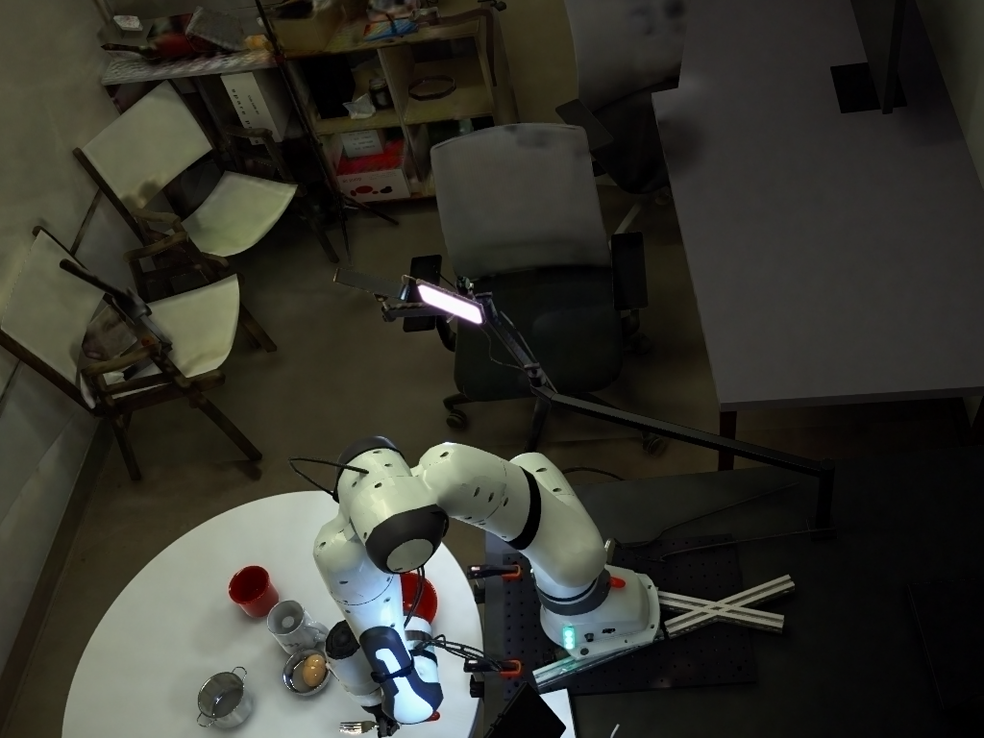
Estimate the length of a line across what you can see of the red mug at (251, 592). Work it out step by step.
Real span ≈ 8.7 cm
Edges: (240, 606), (268, 575)
Span in the image = √((268 - 240)² + (606 - 575)²) = 42 px
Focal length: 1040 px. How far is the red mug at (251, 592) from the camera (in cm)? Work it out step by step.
Depth = focal length · real span / span in the image = 1040 · 8.7 / 42 = 215.4 cm
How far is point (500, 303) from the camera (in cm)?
314.2
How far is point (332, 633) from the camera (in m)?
1.734
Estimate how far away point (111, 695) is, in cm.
221.4
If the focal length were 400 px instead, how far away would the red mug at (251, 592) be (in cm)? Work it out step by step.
Depth = focal length · real span / span in the image = 400 · 8.7 / 42 = 82.9 cm
